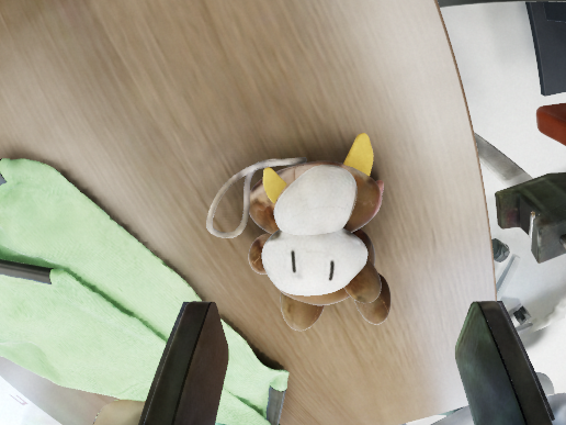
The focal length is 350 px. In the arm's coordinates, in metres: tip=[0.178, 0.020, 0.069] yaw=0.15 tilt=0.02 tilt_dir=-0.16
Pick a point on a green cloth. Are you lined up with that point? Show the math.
Green cloth: pixel (8, 294)
Spot straight below the gripper: (340, 265)
Error right in the picture ≈ -0.203 m
Error up in the picture ≈ -0.047 m
Picture right, in the arm's axes = (cos(yaw), sin(yaw)) = (cos(0.15), sin(0.15)) = (0.989, 0.149)
Picture up, in the arm's axes = (-sin(yaw), cos(yaw)) = (-0.149, 0.989)
Move = error right × picture right + error up × picture up = -0.203 × (0.989, 0.149) + (-0.047) × (-0.149, 0.989) = (-0.194, -0.077) m
Target = tip + move = (0.178, 0.020) + (-0.194, -0.077) = (-0.016, -0.057) m
Length of the move = √((-0.194)² + (-0.077)²) = 0.209 m
Lined up (within 0.02 m)? 0.209 ≥ 0.02, so no
